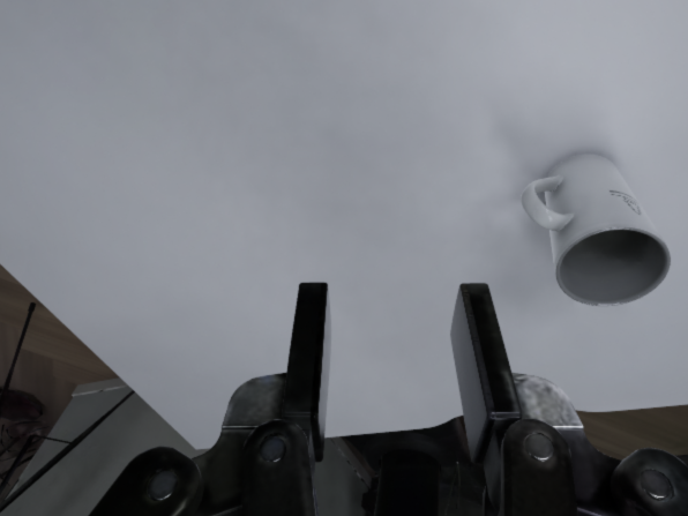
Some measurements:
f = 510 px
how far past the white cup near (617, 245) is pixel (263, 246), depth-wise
16.7 centimeters
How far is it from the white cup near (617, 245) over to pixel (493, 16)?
23.1 centimeters
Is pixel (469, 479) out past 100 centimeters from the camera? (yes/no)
yes
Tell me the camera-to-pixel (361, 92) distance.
46.9 centimeters
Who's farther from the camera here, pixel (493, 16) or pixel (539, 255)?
pixel (539, 255)
